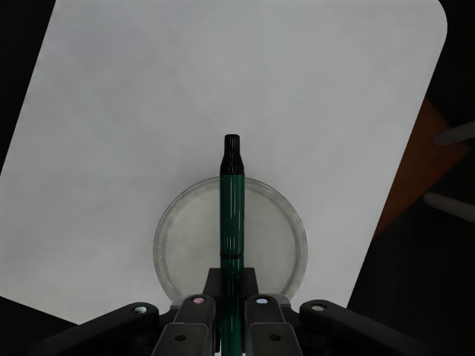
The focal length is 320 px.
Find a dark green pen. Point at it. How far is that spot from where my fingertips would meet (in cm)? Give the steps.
Where the fingertips would meet: at (232, 288), depth ≈ 15.5 cm
Dark green pen: at (232, 167), depth ≈ 13.8 cm
Ahead = object depth - fingertip depth = 13.8 - 15.5 = -1.7 cm
Right of the fingertips ≈ 0.0 cm
Down from the fingertips ≈ -5.9 cm
Straight-line distance = sqrt(ahead^2 + right^2 + down^2) = sqrt((-1.7)^2 + 0.0^2 + (-5.9)^2) = 6.1 cm
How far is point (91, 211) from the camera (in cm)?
30.2
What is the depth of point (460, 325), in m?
0.992
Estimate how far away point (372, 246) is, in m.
0.967
